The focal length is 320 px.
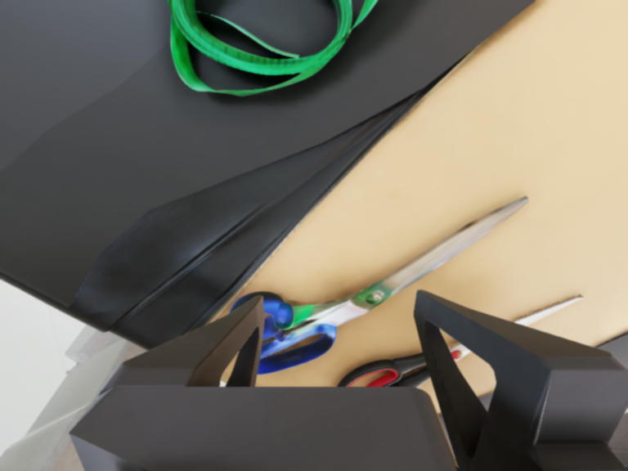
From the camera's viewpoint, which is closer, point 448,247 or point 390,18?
point 390,18

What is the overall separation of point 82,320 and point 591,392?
0.317m

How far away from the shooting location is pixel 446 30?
15.7cm

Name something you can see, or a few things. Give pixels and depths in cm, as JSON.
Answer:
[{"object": "coiled green ribbon", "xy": [218, 51], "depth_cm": 14.4}, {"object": "black fabric", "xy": [363, 129], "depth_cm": 18.5}]

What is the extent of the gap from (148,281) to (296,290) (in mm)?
111

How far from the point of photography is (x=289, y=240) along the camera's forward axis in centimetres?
23.3

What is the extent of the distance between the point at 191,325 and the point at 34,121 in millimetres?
172

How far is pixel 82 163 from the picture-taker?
191 millimetres

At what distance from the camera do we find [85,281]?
23.9 cm

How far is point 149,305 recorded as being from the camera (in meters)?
0.256

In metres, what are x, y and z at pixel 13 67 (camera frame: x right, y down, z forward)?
(-0.150, -0.084, 0.162)

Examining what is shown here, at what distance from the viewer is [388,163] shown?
0.204 meters

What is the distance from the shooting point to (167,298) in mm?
253

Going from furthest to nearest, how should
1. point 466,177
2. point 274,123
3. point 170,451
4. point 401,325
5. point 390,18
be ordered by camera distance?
point 401,325
point 466,177
point 274,123
point 390,18
point 170,451

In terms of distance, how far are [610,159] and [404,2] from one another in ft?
0.551

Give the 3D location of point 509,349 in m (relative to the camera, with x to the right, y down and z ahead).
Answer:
(0.049, 0.028, 0.080)

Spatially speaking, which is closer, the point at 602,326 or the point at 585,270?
the point at 585,270

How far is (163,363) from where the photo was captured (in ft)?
0.243
